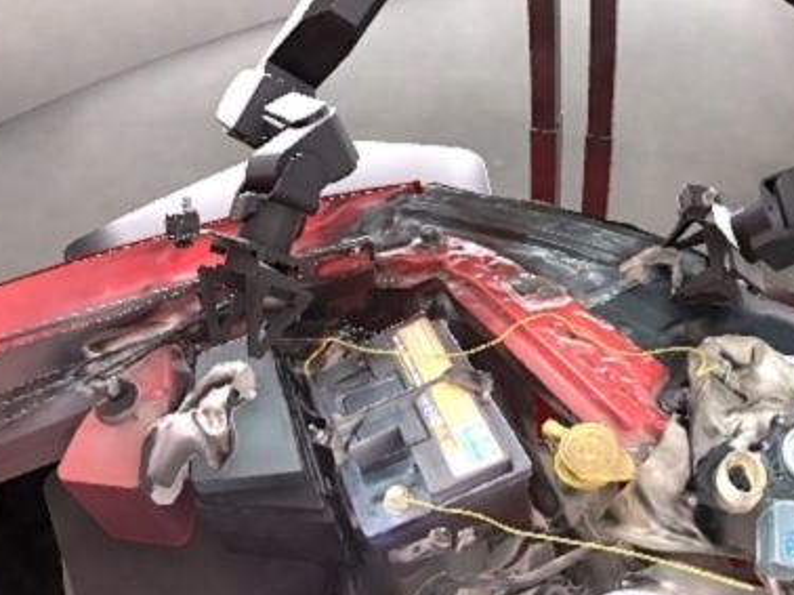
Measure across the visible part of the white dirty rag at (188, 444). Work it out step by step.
Physical size: about 16.0 cm
Edges: (142, 488), (257, 381)
Size in the image = sqrt((257 - 142)^2 + (488 - 381)^2) = 157 px
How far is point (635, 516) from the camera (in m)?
0.543
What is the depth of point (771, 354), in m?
0.572
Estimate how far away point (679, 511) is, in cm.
53.0
